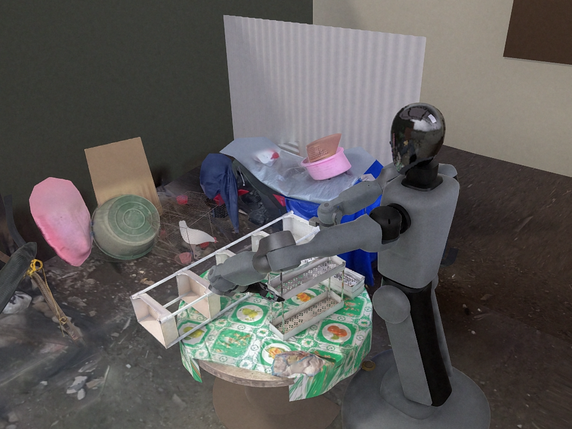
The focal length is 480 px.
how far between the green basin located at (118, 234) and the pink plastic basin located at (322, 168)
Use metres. 1.42 meters
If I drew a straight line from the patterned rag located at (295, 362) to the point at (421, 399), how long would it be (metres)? 0.51 meters
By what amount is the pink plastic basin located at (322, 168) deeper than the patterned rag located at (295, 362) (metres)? 1.04 meters
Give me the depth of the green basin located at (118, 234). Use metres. 3.18 meters
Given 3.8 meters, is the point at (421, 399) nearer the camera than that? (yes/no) Yes
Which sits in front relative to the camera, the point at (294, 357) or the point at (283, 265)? The point at (283, 265)
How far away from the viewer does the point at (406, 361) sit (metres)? 1.82 meters
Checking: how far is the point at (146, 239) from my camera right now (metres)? 3.25 meters
